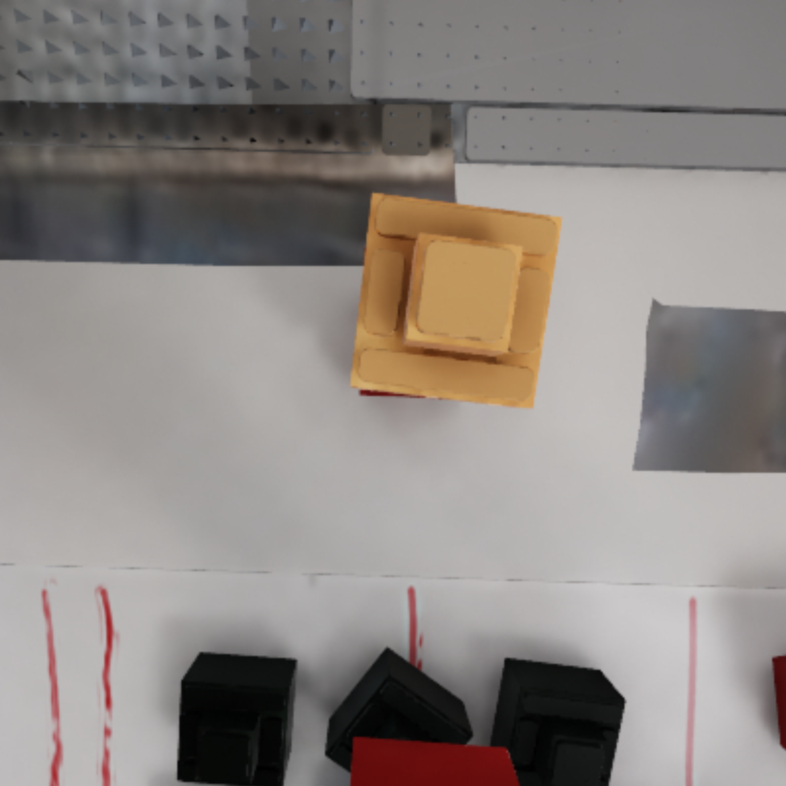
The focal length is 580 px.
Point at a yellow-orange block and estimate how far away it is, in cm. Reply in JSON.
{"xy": [487, 327], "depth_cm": 8.6}
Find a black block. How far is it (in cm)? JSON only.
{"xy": [225, 747], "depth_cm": 15.9}
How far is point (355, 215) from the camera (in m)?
0.172
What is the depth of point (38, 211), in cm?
17.1
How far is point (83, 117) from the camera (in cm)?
16.5
